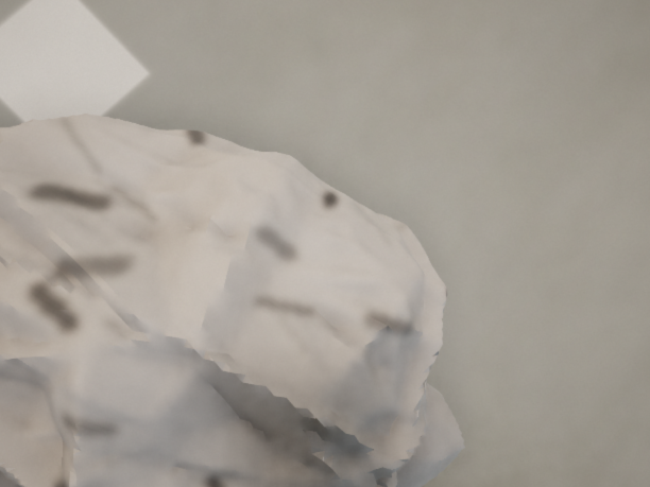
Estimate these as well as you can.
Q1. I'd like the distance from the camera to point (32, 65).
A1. Looks like 155 mm.

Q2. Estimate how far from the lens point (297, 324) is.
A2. Roughly 105 mm.

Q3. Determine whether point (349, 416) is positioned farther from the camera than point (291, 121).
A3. no

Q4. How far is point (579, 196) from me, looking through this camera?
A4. 189 mm.

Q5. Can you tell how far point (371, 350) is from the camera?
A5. I'd estimate 108 mm.

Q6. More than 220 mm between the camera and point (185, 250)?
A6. no

